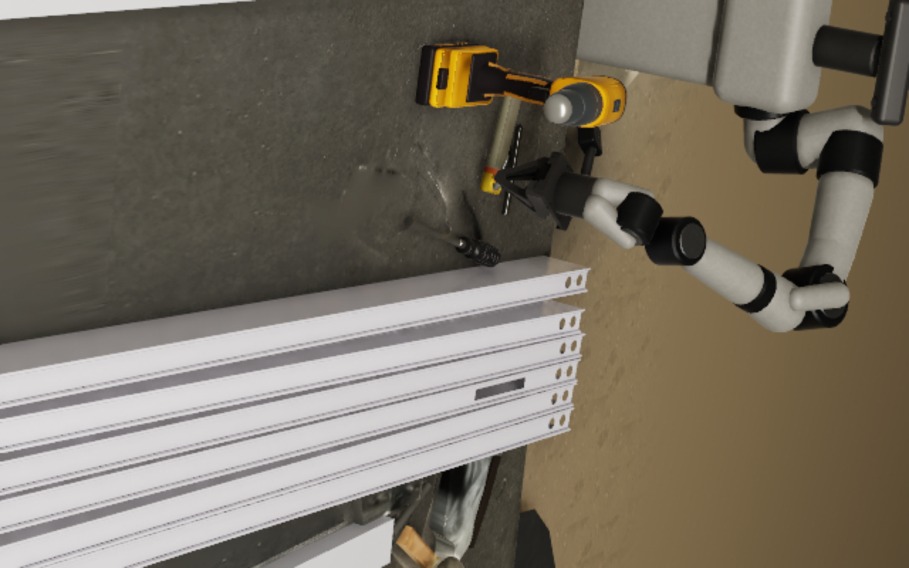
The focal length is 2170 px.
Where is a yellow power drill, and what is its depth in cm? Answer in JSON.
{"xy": [573, 104], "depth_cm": 261.9}
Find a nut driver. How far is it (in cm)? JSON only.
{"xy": [483, 250], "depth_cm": 295.8}
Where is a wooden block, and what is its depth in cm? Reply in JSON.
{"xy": [406, 540], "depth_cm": 299.2}
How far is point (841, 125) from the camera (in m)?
3.065
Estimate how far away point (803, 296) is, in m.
2.911
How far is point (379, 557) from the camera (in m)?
2.908
